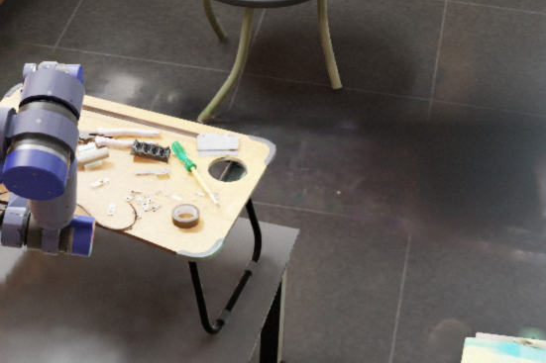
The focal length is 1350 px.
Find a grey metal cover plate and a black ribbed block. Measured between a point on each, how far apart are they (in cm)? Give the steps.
Grey metal cover plate: at (223, 144), depth ~ 282.6 cm
Black ribbed block: at (152, 151), depth ~ 277.2 cm
Gap in the image plane ~ 14.1 cm
Depth gap = 282.6 - 277.2 = 5.4 cm
Total distance = sqrt(gap in the image plane**2 + depth gap**2) = sqrt(14.1**2 + 5.4**2) = 15.1 cm
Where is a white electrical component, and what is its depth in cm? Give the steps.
Pixel: (91, 155)
Opposite edges: (78, 155), (108, 155)
Apparent size = 108 - 78 = 30 px
Real size ~ 6.0 cm
Distance from the camera = focal length * real size / apparent size = 1350 * 6.0 / 30 = 270.0 cm
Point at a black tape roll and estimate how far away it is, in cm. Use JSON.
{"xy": [184, 209], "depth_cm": 264.9}
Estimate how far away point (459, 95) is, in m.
4.247
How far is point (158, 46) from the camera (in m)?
4.313
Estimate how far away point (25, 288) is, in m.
2.849
